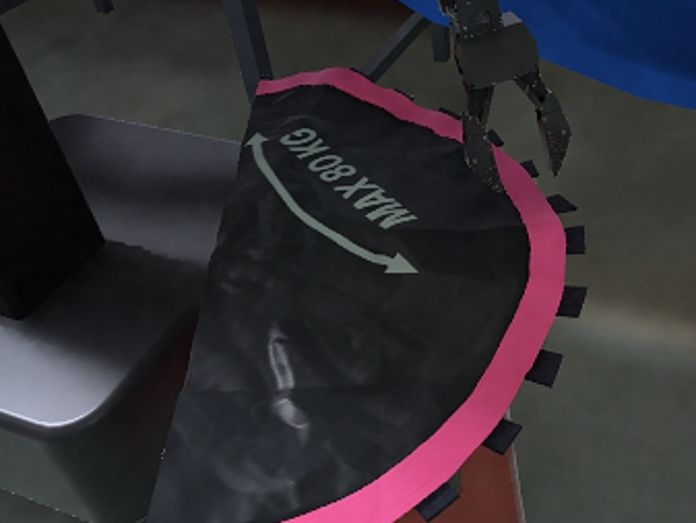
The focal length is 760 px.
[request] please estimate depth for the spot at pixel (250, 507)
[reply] ~25 in
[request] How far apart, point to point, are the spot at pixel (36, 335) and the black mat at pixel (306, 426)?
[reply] ~22 in
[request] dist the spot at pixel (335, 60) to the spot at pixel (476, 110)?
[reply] ~60 in
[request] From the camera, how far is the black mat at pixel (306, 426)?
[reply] ~27 in
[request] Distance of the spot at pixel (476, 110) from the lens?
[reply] ~31 in
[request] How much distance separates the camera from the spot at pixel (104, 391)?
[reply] ~39 in
